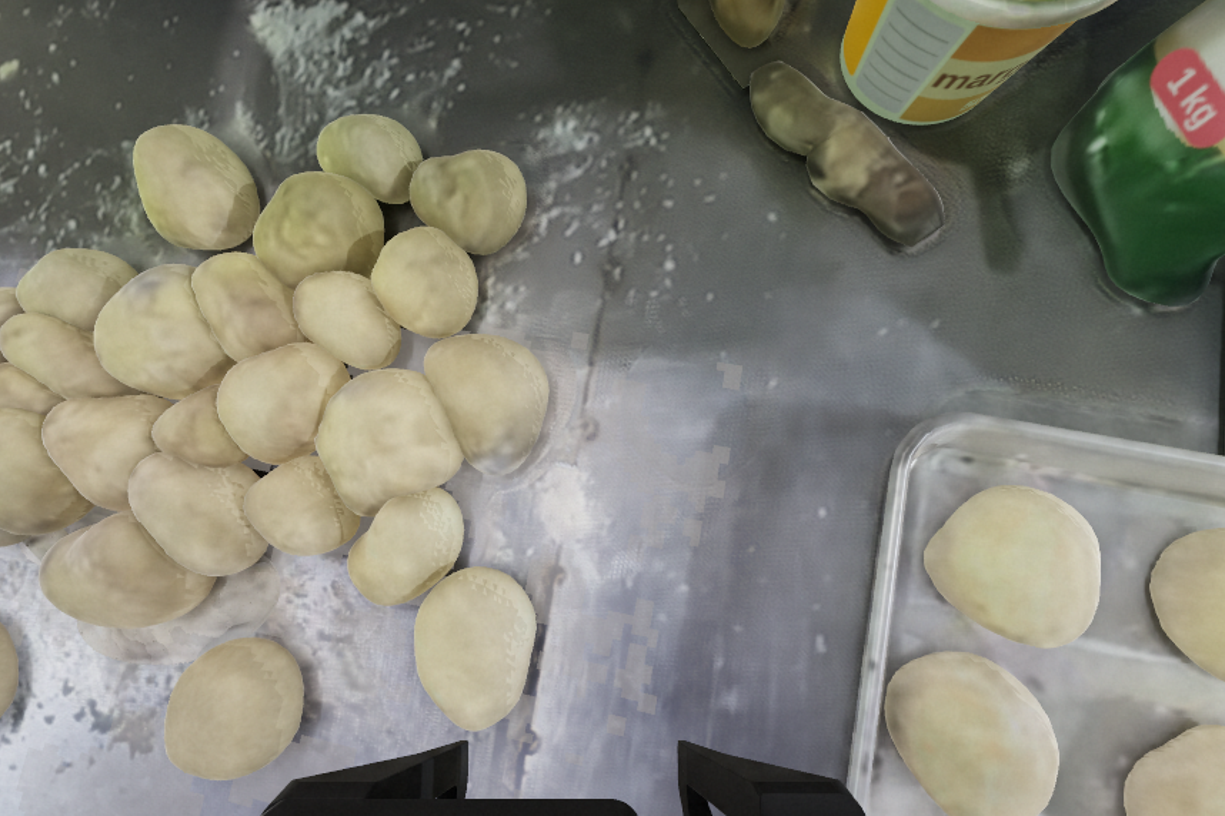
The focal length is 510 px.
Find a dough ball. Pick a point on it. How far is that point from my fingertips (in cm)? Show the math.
Where the fingertips would meet: pixel (573, 761), depth: about 16.6 cm
Dough ball: pixel (270, 400), depth: about 26.3 cm
Ahead = object depth - fingertip depth = 26.3 - 16.6 = 9.7 cm
Right of the fingertips: about -15.7 cm
Down from the fingertips: about -11.8 cm
Total distance = sqrt(ahead^2 + right^2 + down^2) = sqrt(9.7^2 + (-15.7)^2 + (-11.8)^2) = 21.9 cm
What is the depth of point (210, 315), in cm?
27.9
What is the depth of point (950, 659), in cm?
22.9
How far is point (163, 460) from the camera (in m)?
0.277
